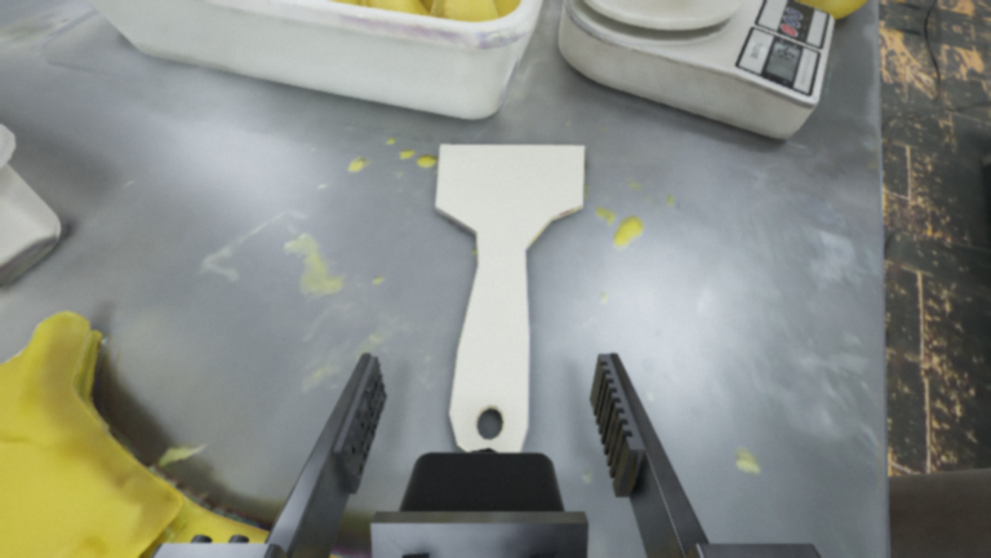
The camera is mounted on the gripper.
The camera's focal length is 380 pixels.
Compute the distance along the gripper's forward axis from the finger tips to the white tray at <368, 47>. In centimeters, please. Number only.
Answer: 21.5
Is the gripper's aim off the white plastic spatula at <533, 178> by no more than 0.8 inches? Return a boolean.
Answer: False
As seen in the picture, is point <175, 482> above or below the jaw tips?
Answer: Below
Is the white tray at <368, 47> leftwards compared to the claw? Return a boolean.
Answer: True
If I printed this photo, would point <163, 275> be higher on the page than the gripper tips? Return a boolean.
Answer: True
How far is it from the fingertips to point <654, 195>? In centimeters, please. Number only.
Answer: 19.3
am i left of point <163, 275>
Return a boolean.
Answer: False
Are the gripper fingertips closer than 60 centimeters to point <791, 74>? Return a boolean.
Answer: True
